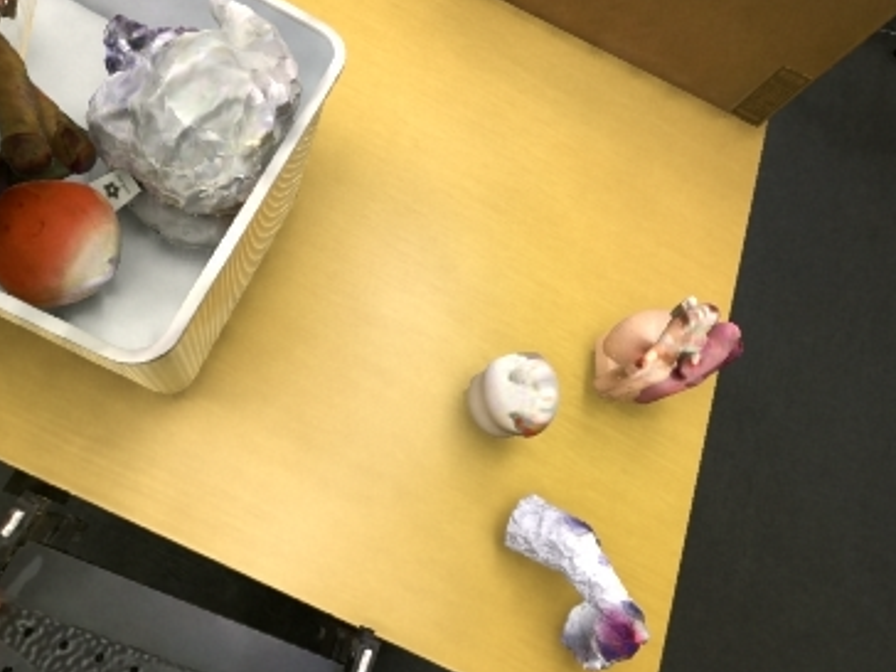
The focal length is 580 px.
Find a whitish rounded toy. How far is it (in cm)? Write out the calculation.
Location: (508, 409)
Opposite edges: (513, 355), (513, 435)
Size in pixels = 435 - 355 = 80 px
Real size ≈ 6.6 cm
Distance from the camera = focal length * real size / size in pixels = 580 * 6.6 / 80 = 47.9 cm
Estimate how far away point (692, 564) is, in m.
1.38
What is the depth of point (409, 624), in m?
0.47
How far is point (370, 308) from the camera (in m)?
0.55
